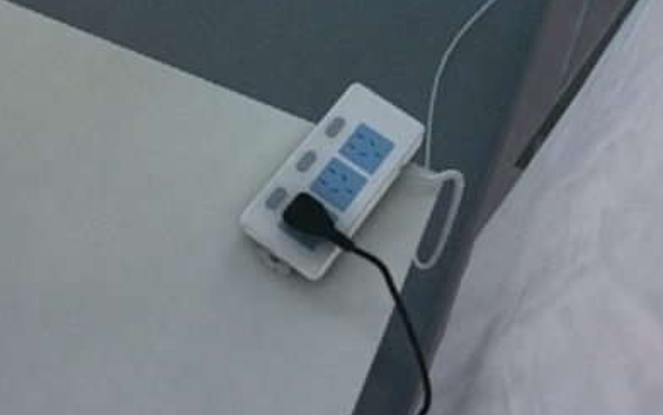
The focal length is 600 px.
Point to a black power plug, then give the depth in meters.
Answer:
(311, 218), 0.477 meters

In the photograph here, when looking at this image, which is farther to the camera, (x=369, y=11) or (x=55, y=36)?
(x=369, y=11)

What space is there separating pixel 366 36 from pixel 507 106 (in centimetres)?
39.0

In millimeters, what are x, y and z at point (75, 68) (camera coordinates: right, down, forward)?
(-238, -131, 582)

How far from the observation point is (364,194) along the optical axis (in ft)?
1.663

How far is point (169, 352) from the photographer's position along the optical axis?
1.632 ft

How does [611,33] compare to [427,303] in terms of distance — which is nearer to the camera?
[611,33]

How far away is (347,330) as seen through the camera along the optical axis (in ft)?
1.642

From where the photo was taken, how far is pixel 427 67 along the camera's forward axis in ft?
4.740

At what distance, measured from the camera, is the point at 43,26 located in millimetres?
598

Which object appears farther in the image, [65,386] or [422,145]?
[422,145]

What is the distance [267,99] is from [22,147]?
89.2cm

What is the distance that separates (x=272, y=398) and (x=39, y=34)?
1.331ft

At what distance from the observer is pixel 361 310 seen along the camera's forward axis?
0.506 meters

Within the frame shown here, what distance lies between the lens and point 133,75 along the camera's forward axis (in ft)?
1.902

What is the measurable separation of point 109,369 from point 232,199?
16.3cm

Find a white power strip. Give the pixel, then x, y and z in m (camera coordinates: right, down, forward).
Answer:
(342, 162), at (0.010, -0.039, 0.516)

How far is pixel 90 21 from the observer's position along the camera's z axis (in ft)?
4.884

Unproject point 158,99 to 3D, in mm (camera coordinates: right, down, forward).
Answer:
(-159, -101, 571)
